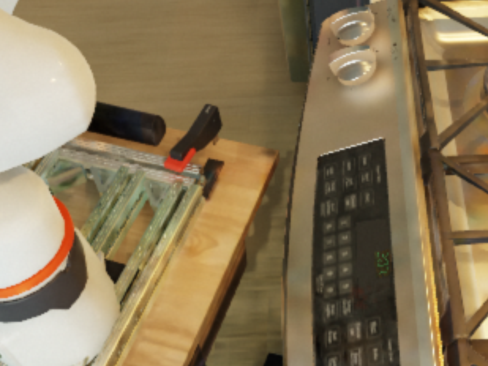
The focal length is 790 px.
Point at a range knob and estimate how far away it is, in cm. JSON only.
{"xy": [357, 26], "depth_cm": 99.0}
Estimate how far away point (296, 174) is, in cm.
89.9
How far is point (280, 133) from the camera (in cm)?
210.8
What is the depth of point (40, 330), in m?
0.796
